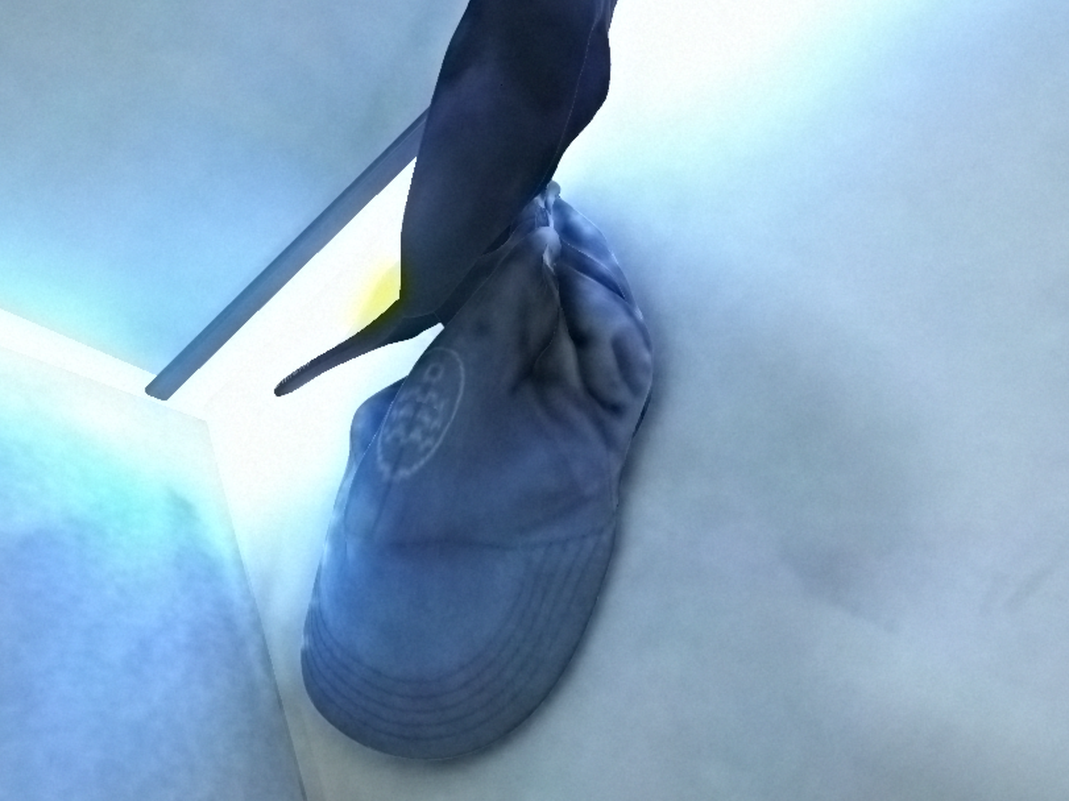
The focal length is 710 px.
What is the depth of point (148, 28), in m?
0.32
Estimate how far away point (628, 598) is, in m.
0.29
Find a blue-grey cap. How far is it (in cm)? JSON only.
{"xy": [558, 384], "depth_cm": 28.4}
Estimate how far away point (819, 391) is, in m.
0.28
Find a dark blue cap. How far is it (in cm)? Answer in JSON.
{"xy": [560, 3], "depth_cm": 24.0}
